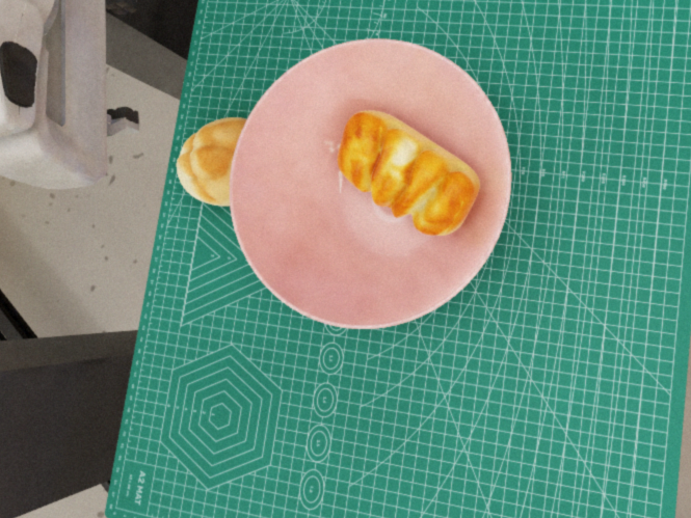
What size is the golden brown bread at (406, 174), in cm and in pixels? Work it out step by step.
True span: about 11.4 cm
Edge pixels: (343, 133), (467, 213)
Apparent span = sqrt((467 - 343)^2 + (213 - 133)^2) = 148 px
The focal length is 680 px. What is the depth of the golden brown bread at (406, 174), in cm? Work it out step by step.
Depth = focal length * true span / apparent span = 680 * 11.4 / 148 = 52.4 cm
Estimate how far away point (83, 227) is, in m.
1.52
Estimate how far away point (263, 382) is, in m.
0.56
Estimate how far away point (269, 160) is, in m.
0.52
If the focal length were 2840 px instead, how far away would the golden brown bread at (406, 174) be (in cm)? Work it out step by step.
Depth = focal length * true span / apparent span = 2840 * 11.4 / 148 = 218.8 cm
